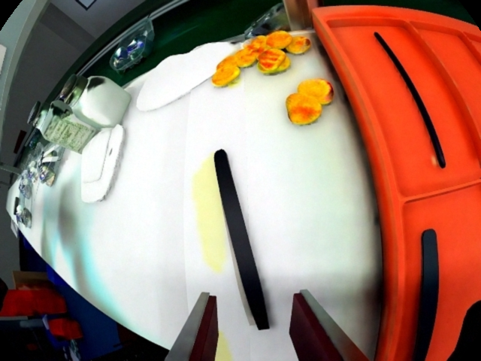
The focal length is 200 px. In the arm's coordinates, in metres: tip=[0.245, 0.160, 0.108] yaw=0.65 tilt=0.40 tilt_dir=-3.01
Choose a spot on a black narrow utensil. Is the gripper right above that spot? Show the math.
Black narrow utensil: pixel (234, 212)
Spot straight below the gripper: (277, 283)
Gap right in the image ≈ -0.031 m
Gap up in the image ≈ 0.053 m
Image right, in the arm's axes = (cos(yaw), sin(yaw)) = (cos(0.65), sin(0.65)) = (0.796, 0.605)
Image up, in the arm's axes = (-sin(yaw), cos(yaw)) = (-0.605, 0.796)
Move = gap right × image right + gap up × image up = -0.031 × (0.796, 0.605) + 0.053 × (-0.605, 0.796) = (-0.057, 0.023) m
New position = tip + move = (0.245, 0.160) + (-0.057, 0.023) = (0.188, 0.183) m
Length of the move = √((-0.057)² + 0.023²) = 0.061 m
Lined up (within 0.02 m)? 0.061 ≥ 0.02, so no
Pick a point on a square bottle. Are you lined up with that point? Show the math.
Square bottle: pixel (86, 94)
Spot straight below the gripper: (277, 283)
Gap right in the image ≈ -0.212 m
Gap up in the image ≈ 0.192 m
Image right, in the arm's axes = (cos(yaw), sin(yaw)) = (cos(0.65), sin(0.65)) = (0.796, 0.605)
Image up, in the arm's axes = (-sin(yaw), cos(yaw)) = (-0.605, 0.796)
Move = gap right × image right + gap up × image up = -0.212 × (0.796, 0.605) + 0.192 × (-0.605, 0.796) = (-0.285, 0.025) m
New position = tip + move = (0.245, 0.160) + (-0.285, 0.025) = (-0.040, 0.185) m
Length of the move = √((-0.285)² + 0.025²) = 0.286 m
Lined up (within 0.02 m)? 0.286 ≥ 0.02, so no
